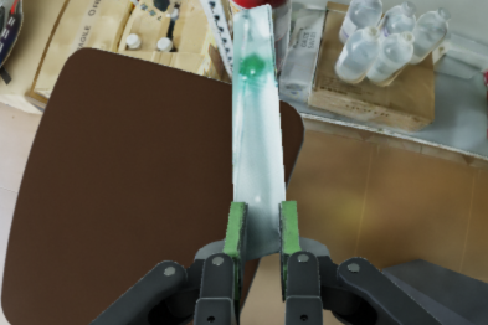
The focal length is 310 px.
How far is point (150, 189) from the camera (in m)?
0.230
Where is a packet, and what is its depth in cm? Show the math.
Pixel: (252, 129)
Endpoints: (232, 133), (280, 132)
Span in the image = √((280 − 232)² + (133 − 132)²) = 48 px
Physical span ≈ 2.5 cm
Depth = focal length × physical span ÷ span in the image = 310 × 2.5 ÷ 48 = 16.1 cm
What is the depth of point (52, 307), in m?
0.224
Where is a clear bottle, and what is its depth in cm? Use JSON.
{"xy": [396, 61], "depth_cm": 59.5}
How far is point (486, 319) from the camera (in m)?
0.406
